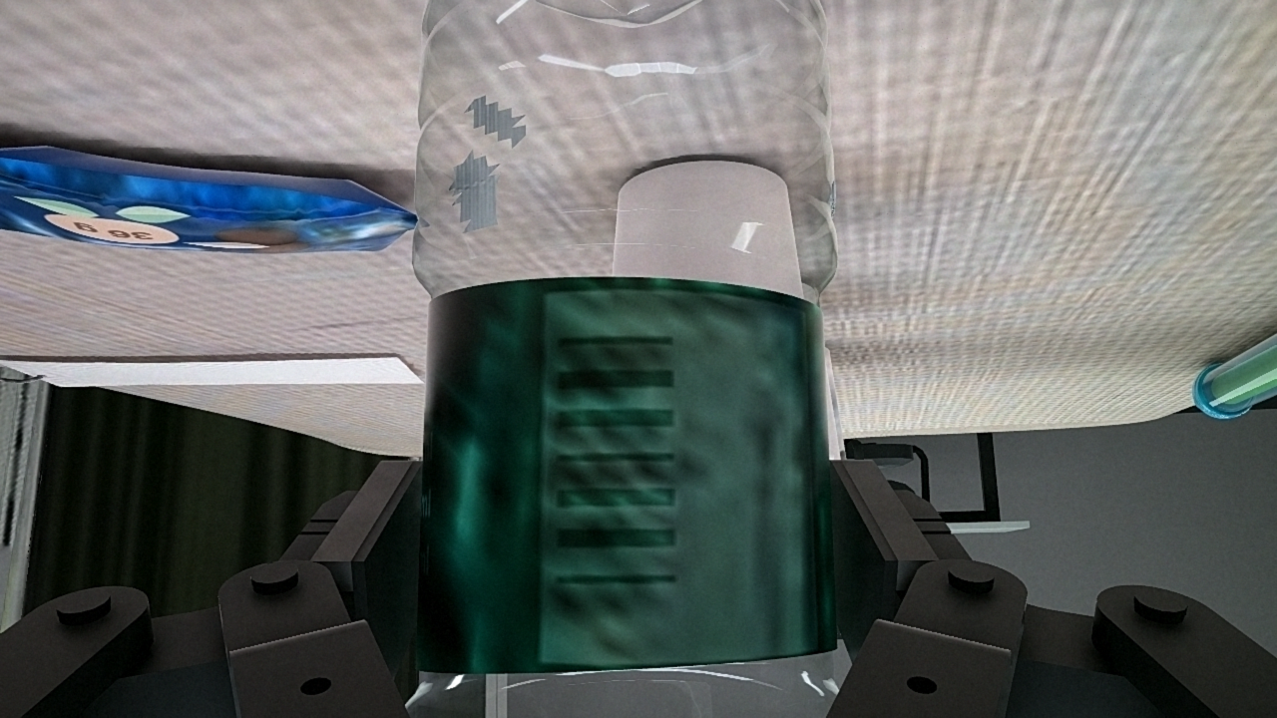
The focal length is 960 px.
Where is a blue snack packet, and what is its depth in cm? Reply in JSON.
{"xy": [255, 223], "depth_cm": 26.4}
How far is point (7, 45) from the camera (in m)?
0.203
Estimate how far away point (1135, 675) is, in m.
0.096
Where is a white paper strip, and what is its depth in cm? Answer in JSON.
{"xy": [178, 376], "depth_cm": 53.2}
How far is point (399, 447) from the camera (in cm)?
90.6
